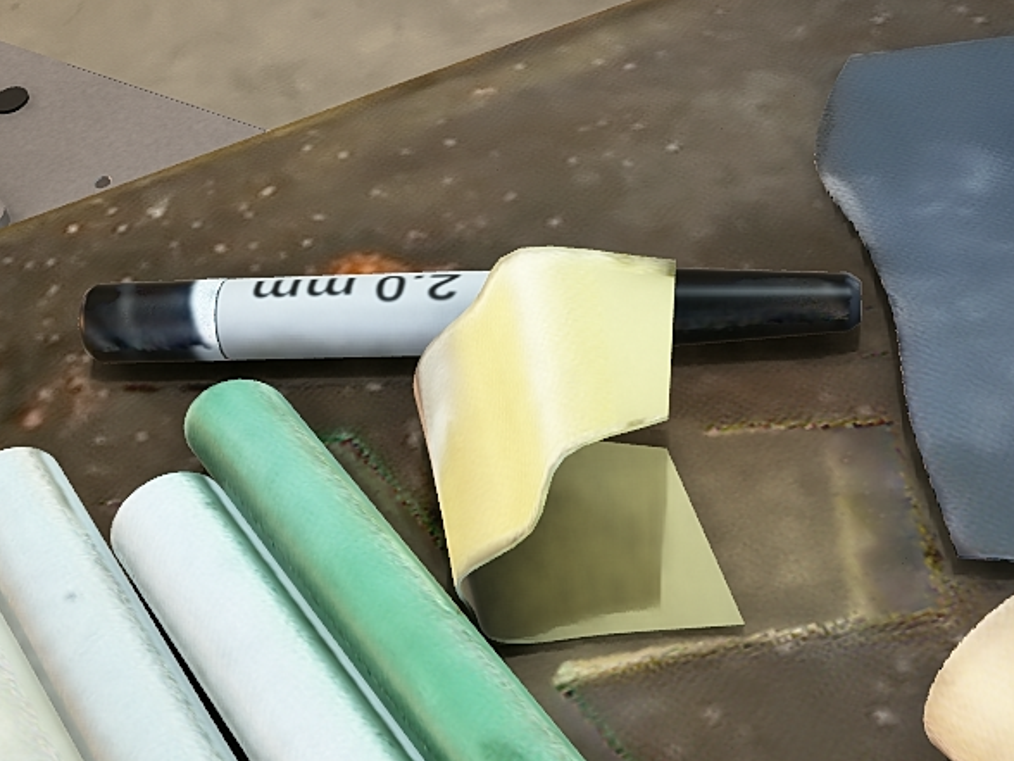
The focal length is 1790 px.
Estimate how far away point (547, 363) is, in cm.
26.9
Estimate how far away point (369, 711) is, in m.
0.264
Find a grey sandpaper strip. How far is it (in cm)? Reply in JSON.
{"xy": [944, 145], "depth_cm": 34.4}
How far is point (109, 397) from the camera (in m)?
0.348
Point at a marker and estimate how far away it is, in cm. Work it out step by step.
Position in the image: (402, 297)
Edges: (283, 278), (286, 358)
Size in pixels = sqrt((286 - 283)**2 + (358 - 278)**2) = 80 px
True size ~ 1.5 cm
Depth = focal length * true size / size in pixels = 1790 * 1.5 / 80 = 33.6 cm
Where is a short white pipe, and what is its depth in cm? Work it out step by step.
Position in the image: (187, 554)
Edges: (244, 752), (356, 669)
Size in pixels = sqrt((356 - 244)**2 + (752 - 669)**2) = 139 px
True size ~ 2.1 cm
Depth = focal length * true size / size in pixels = 1790 * 2.1 / 139 = 27.0 cm
